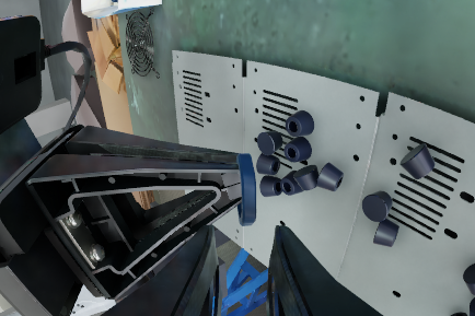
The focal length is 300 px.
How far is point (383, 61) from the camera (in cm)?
15.1
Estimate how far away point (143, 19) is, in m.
0.33
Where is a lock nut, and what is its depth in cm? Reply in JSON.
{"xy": [244, 217], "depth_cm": 10.4}
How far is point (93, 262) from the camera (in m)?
0.12
